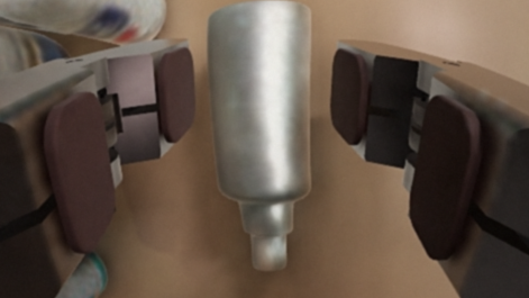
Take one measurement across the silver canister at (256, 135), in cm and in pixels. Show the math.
True span ≈ 4.2 cm
Edges: (212, 135), (309, 135)
Span in the image = 309 − 212 = 97 px
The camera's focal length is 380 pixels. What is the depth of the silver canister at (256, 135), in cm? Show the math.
Depth = focal length × true span ÷ span in the image = 380 × 4.2 ÷ 97 = 16.5 cm
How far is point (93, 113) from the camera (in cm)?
7.2
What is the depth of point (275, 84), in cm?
14.9
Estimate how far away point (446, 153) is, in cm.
6.1
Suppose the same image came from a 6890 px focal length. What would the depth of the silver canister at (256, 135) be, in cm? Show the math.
Depth = focal length × true span ÷ span in the image = 6890 × 4.2 ÷ 97 = 298.3 cm
